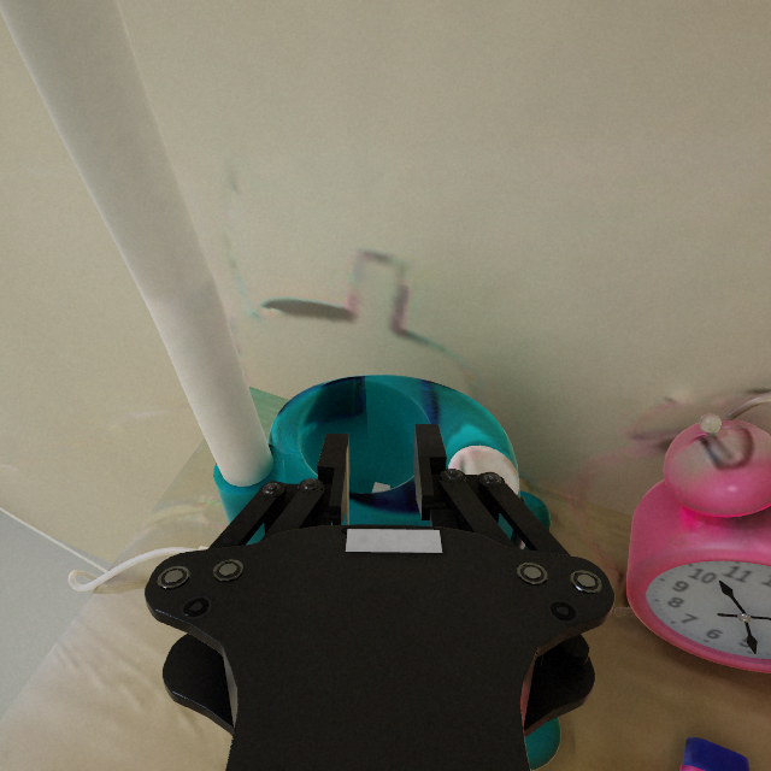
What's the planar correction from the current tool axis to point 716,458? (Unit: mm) right 116 / down 12
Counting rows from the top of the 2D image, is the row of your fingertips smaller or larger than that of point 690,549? smaller
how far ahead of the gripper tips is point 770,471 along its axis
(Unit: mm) 8
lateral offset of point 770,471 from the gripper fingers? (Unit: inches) right 5.2
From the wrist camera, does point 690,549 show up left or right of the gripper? right
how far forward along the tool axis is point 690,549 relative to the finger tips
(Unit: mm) 7
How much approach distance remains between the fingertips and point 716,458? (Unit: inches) 0.5
